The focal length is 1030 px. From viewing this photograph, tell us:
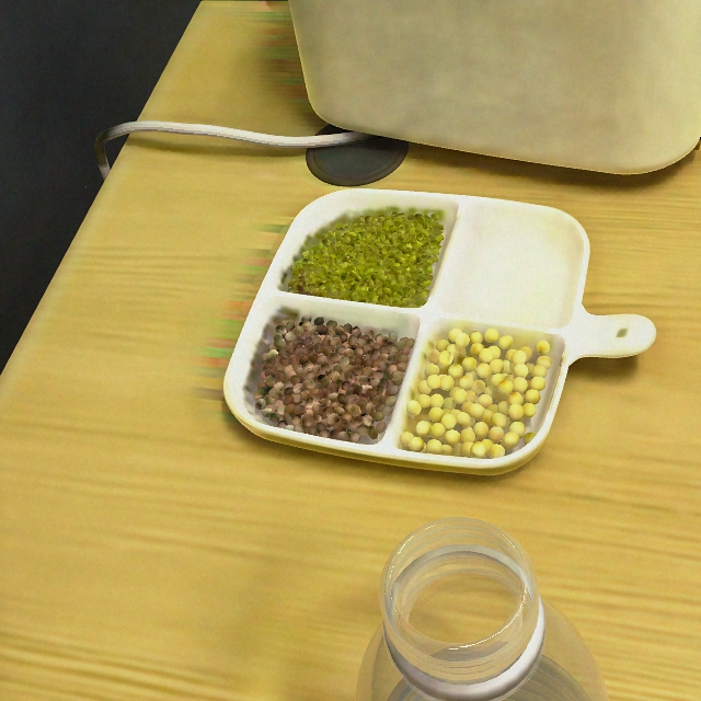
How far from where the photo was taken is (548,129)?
1.774 feet

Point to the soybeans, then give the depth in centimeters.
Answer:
(413,408), 47.5 centimeters

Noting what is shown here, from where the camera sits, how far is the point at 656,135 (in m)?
0.52

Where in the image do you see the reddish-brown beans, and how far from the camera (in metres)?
(380, 358), 0.503 metres

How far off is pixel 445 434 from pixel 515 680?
10.84 inches

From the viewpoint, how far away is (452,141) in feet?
1.88

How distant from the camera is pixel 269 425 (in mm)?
497

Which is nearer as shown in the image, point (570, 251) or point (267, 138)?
point (570, 251)

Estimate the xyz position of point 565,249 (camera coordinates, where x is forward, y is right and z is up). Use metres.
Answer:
(0.533, 0.111, 0.052)

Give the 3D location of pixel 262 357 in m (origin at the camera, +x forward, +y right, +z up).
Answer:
(0.516, -0.044, -0.004)

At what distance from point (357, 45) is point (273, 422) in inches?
8.29

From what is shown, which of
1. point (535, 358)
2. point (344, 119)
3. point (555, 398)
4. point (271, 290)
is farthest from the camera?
point (344, 119)

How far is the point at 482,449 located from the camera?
451 mm

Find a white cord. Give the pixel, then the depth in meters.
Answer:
(226, 130), 0.616 meters

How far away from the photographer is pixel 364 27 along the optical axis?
21.29 inches

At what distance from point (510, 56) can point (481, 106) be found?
3.8cm

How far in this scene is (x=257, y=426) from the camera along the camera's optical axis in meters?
0.48

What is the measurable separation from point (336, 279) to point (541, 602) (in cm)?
33.9

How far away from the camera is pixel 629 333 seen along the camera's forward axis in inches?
18.59

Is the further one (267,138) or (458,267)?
(267,138)
